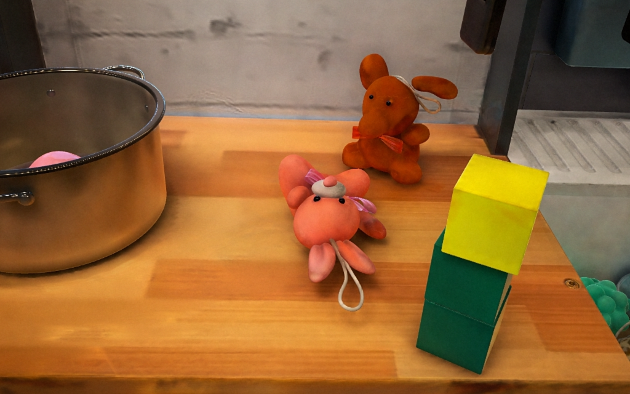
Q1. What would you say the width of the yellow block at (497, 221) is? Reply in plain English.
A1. Somewhere near 29 mm.

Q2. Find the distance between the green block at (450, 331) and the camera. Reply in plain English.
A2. It's 238 mm away.

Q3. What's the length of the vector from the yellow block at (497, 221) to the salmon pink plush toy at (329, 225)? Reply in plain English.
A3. ~101 mm

